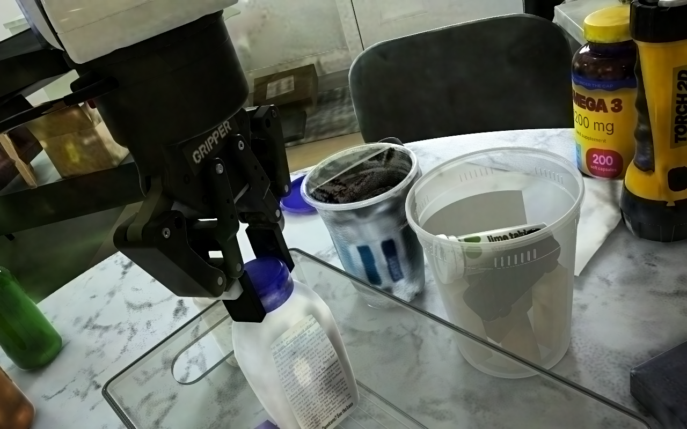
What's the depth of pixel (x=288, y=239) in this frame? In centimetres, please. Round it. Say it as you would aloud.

sixty-five centimetres

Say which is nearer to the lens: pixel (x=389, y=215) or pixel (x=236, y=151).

pixel (x=236, y=151)

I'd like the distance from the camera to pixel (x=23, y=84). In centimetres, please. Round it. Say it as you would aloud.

twenty-six centimetres

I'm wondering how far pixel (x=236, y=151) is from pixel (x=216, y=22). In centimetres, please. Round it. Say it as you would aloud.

seven centimetres

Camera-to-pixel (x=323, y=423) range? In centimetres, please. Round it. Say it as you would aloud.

forty centimetres

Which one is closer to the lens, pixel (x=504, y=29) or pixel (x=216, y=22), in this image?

pixel (x=216, y=22)

